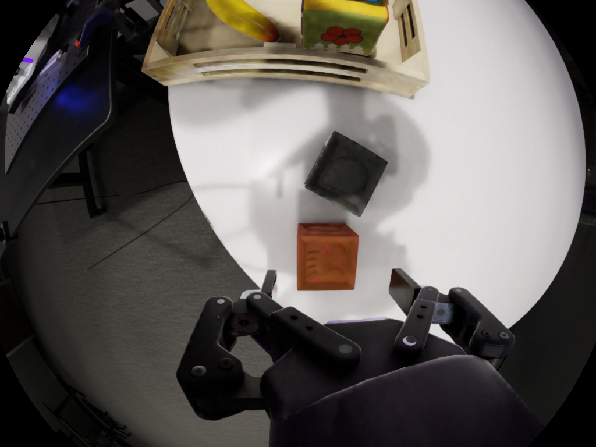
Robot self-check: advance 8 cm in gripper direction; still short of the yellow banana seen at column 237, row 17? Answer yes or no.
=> No.
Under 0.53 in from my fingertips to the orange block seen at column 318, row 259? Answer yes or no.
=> No.
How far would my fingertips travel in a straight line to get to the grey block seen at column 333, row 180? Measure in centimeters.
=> 7.6 cm.
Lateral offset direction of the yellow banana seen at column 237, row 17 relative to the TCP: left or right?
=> Left.
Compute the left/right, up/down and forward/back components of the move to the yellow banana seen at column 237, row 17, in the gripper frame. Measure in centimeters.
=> 9.4 cm to the left, 26.0 cm up, 4.5 cm forward.
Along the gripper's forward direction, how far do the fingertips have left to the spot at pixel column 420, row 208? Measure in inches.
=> 3.0 in.
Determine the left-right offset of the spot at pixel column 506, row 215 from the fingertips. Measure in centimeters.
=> 30.1 cm to the right.
